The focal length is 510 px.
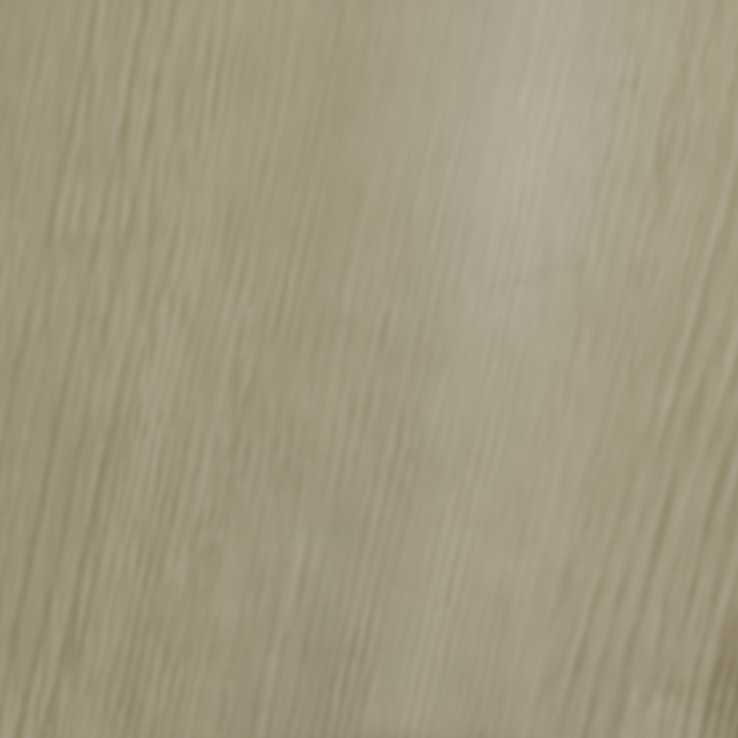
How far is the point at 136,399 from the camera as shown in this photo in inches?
4.91

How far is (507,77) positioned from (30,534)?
0.150m

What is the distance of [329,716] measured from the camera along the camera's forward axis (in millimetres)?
101

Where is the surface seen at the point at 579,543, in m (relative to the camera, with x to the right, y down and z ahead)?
(0.048, 0.041, 0.104)

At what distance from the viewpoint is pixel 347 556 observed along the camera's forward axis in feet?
0.361

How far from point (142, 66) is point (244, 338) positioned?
0.065m

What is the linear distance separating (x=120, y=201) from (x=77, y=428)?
0.172ft

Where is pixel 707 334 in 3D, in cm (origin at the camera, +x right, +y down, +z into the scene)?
(7.8, -0.6, 11.3)

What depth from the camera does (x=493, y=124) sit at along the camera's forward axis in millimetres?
130

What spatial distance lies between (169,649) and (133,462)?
0.143 ft

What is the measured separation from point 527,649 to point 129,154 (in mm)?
145

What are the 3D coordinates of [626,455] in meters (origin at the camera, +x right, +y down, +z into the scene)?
(0.059, 0.021, 0.108)

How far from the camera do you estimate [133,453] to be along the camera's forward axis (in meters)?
0.122

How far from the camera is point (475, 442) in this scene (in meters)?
0.113

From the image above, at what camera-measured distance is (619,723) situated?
0.093 meters

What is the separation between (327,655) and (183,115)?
5.00 inches

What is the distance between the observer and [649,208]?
0.398 feet

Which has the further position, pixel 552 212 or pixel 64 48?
pixel 64 48

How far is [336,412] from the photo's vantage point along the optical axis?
4.66 inches
